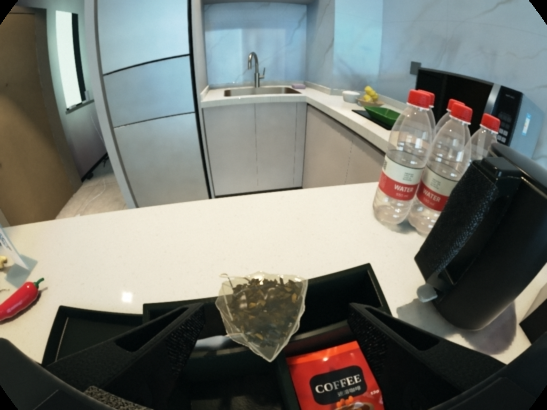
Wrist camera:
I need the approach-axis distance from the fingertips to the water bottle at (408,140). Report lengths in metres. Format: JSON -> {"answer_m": 0.145}
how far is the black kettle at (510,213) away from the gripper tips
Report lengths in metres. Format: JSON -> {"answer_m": 0.196}
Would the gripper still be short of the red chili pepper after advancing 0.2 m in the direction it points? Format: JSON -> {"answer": false}
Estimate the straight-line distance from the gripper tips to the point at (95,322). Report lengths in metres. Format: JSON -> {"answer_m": 0.234}
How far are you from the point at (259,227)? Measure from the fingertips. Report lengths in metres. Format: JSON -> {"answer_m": 0.229}
